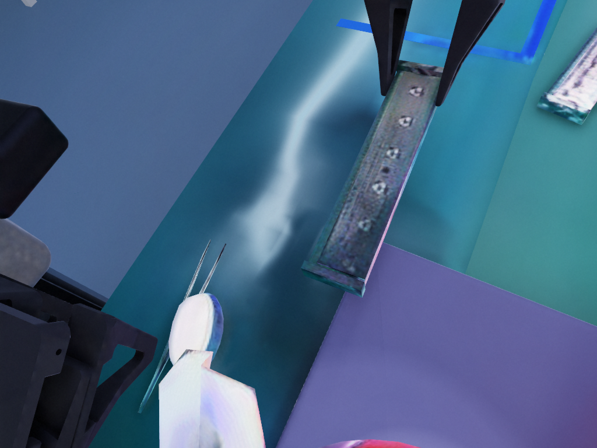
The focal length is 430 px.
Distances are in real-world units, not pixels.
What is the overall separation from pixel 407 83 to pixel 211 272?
21.7cm

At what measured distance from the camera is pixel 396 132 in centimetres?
30.1

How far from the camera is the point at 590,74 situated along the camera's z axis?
0.376 m

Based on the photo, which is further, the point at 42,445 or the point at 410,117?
the point at 410,117

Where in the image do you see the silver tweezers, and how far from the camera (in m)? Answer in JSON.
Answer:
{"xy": [163, 363], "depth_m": 0.330}

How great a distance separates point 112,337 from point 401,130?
224mm

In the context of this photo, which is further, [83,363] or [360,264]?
[360,264]

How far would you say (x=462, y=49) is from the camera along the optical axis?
272mm

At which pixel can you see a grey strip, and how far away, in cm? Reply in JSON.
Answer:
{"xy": [367, 179], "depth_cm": 28.7}

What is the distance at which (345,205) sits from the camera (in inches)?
11.03

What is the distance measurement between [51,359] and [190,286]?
200 millimetres

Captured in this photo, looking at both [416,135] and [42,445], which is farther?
[416,135]

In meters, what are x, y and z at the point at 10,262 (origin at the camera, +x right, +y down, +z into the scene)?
(-0.257, 0.035, 0.379)

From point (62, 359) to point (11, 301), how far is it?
3.6 centimetres

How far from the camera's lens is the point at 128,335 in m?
0.207

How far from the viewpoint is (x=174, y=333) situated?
1.056ft

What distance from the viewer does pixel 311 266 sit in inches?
10.30

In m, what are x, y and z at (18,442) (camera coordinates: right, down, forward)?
(-0.100, 0.078, 0.152)

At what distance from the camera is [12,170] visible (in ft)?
0.515
